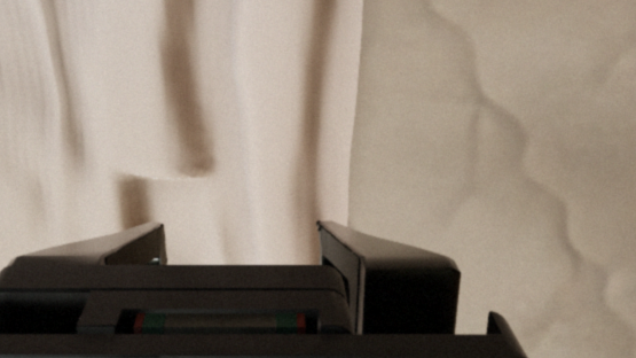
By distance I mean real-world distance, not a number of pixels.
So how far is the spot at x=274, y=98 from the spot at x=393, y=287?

roughly 152 mm

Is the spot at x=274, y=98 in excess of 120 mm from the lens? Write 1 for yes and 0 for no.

1

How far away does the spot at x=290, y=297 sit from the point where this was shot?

roughly 126 mm

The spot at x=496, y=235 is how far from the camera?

roughly 339 mm

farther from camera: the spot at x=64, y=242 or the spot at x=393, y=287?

the spot at x=64, y=242

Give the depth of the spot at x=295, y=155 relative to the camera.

roughly 298 mm

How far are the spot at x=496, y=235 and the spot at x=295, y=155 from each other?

roughly 109 mm

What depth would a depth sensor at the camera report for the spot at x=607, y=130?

roughly 306 mm

